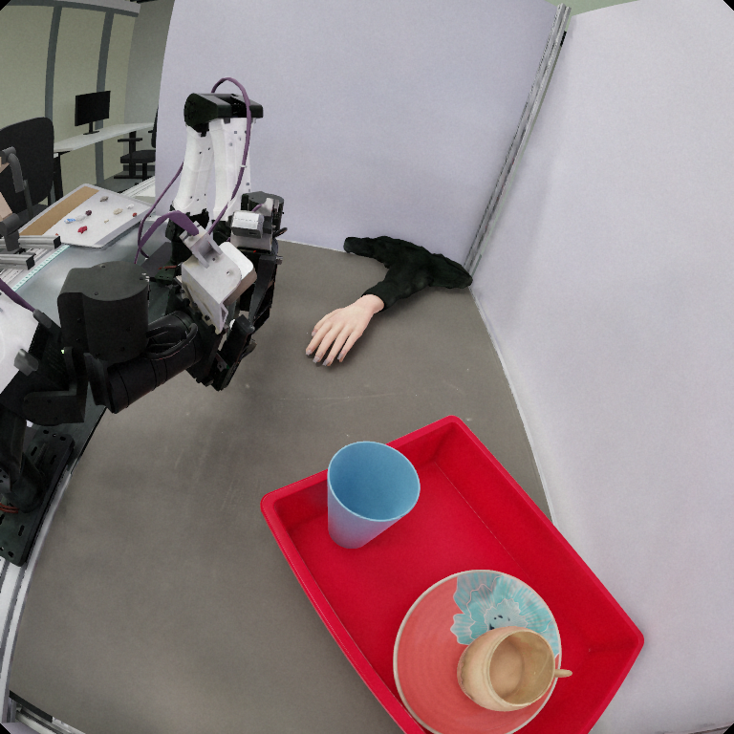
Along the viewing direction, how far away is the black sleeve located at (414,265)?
about 898 millimetres
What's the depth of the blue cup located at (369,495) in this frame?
about 397 millimetres
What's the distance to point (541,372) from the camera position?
about 669 millimetres
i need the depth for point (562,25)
about 513 millimetres
